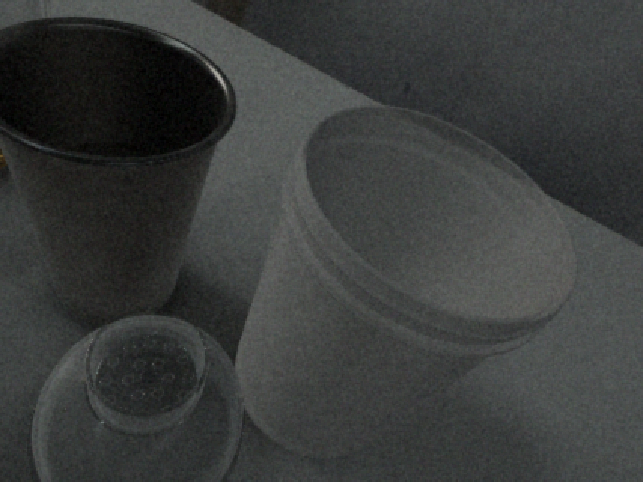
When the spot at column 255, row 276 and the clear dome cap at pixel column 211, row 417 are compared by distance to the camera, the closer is the clear dome cap at pixel column 211, row 417.
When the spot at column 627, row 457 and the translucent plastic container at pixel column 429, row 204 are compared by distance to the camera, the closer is the translucent plastic container at pixel column 429, row 204.
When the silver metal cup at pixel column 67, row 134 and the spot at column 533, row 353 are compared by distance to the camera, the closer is the silver metal cup at pixel column 67, row 134.
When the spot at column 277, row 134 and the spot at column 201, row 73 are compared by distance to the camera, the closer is the spot at column 201, row 73.
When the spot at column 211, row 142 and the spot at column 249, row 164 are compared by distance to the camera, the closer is the spot at column 211, row 142.
